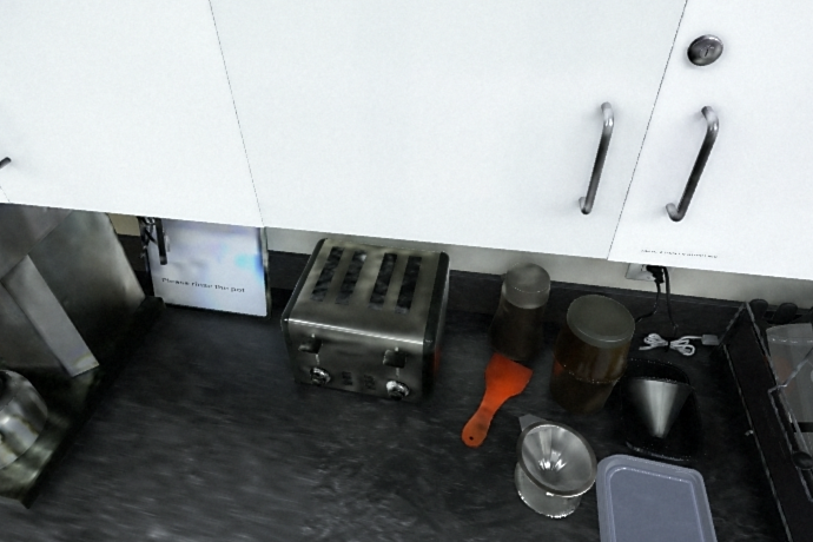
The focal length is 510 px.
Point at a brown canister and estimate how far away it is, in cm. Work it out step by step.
Position in the image: (588, 351)
Edge pixels: (583, 381), (604, 297)
Apparent span = √((604 - 583)² + (381 - 297)²) = 87 px
Actual span ≈ 14.0 cm
Distance = focal length · actual span / apparent span = 510 · 14.0 / 87 = 82.1 cm
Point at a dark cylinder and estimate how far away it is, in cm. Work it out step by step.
Position in the image: (517, 326)
Edge pixels: (513, 360), (524, 262)
Apparent span = √((524 - 513)² + (360 - 262)²) = 99 px
Actual span ≈ 19.7 cm
Distance = focal length · actual span / apparent span = 510 · 19.7 / 99 = 101.5 cm
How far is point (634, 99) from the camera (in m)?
0.439
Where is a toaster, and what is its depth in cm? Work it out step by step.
Position in the image: (349, 316)
Edge pixels: (286, 305), (443, 330)
Apparent span = √((443 - 286)² + (330 - 305)²) = 159 px
Actual span ≈ 27.5 cm
Distance = focal length · actual span / apparent span = 510 · 27.5 / 159 = 88.2 cm
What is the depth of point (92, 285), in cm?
96.7
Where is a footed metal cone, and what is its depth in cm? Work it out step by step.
Position in the image: (567, 475)
Edge pixels: (551, 517), (559, 423)
Apparent span = √((559 - 551)² + (517 - 423)²) = 94 px
Actual span ≈ 13.6 cm
Distance = focal length · actual span / apparent span = 510 · 13.6 / 94 = 73.8 cm
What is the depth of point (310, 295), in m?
0.904
